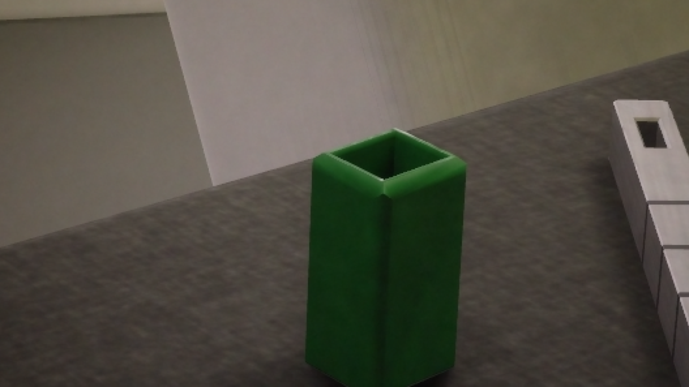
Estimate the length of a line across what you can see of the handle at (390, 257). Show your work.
True span ≈ 2.7 cm
Endpoints: (309, 254), (460, 261)
Span in pixels = √((460 − 309)² + (261 − 254)²) = 151 px
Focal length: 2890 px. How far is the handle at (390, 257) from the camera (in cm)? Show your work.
Depth = focal length × true span ÷ span in pixels = 2890 × 2.7 ÷ 151 = 51.7 cm
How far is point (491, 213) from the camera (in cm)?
60.1
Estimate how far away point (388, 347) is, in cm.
51.8
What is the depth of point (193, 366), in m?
0.534
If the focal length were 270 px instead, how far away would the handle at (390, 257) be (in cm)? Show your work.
Depth = focal length × true span ÷ span in pixels = 270 × 2.7 ÷ 151 = 4.8 cm
